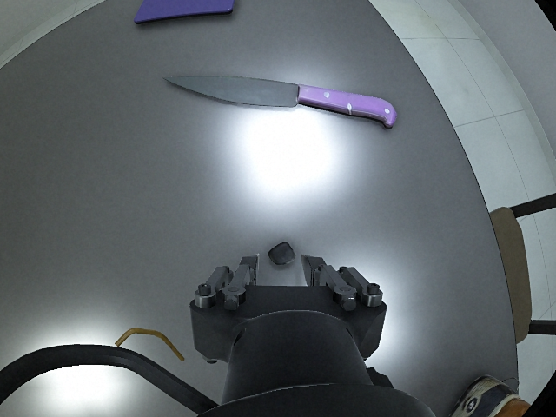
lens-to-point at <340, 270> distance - 16.1 cm
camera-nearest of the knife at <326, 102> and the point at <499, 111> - The knife at <326, 102>
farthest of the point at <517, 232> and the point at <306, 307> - The point at <517, 232>
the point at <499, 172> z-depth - 112.2 cm
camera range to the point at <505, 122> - 119.0 cm
